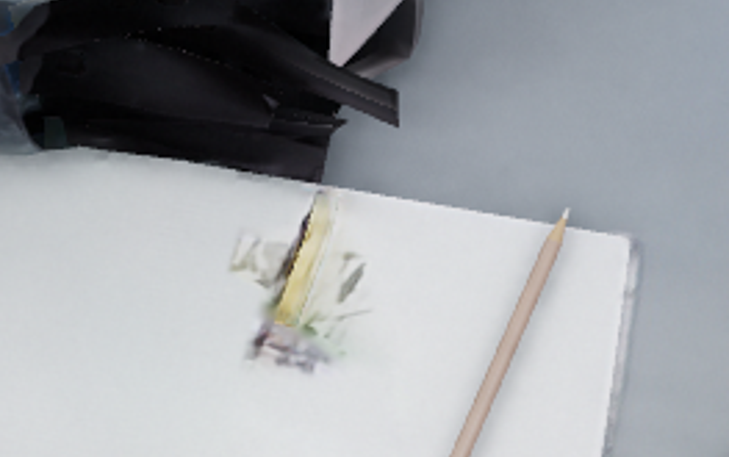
What distance separates the light brown pencil @ (533, 283) from the camera?
Roughly 66.6 centimetres from the viewpoint.
Give me the depth of the point at (350, 250).
Depth: 69.2 centimetres.
the depth at the point at (541, 433)?
That's 64.7 centimetres.
is the camera less than 40 centimetres away from the point at (225, 444)
no
The light brown pencil @ (533, 283) is how far from the point at (137, 42)?
It comes to 21.0 centimetres.
The point at (137, 42) — depth?
The depth is 68.1 centimetres.
What's the length of the vector from the point at (81, 173) to the point at (225, 444)?
They're about 15.9 centimetres apart.
